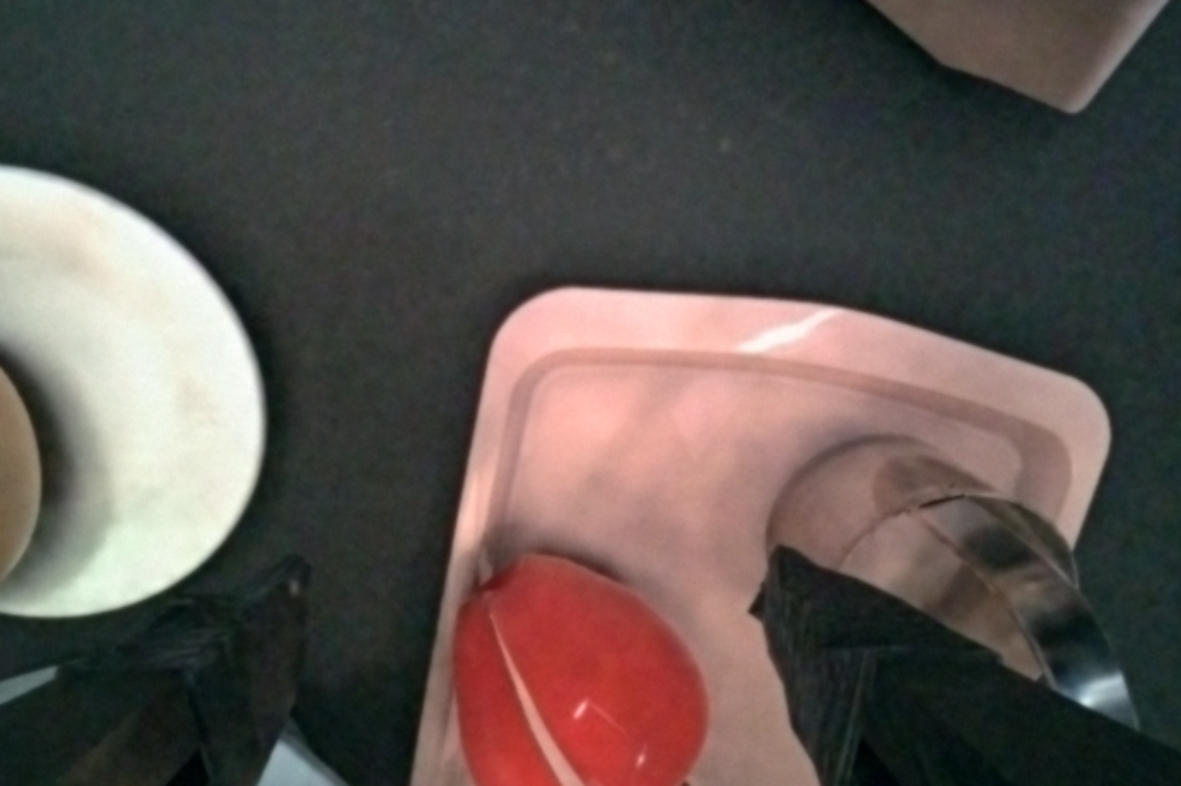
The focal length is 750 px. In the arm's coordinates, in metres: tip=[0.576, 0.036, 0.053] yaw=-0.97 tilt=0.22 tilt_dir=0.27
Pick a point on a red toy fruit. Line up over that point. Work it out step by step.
Red toy fruit: at (573, 621)
Going straight down, the gripper lands at: (518, 405)
Gap right in the picture ~ 0.010 m
Gap up in the picture ~ -0.035 m
Picture right, in the arm's axes = (cos(yaw), sin(yaw)) = (cos(-0.97), sin(-0.97)) = (0.565, -0.825)
Picture up, in the arm's axes = (-sin(yaw), cos(yaw)) = (0.825, 0.565)
Move = gap right * picture right + gap up * picture up = 0.010 * (0.565, -0.825) + (-0.035) * (0.825, 0.565) = (-0.023, -0.028) m
Target = tip + move = (0.576, 0.036) + (-0.023, -0.028) = (0.553, 0.008) m
Distance to move = sqrt((-0.023)**2 + (-0.028)**2) = 0.036 m
Lined up before moving (within 0.02 m)? 0.036 >= 0.02, so no
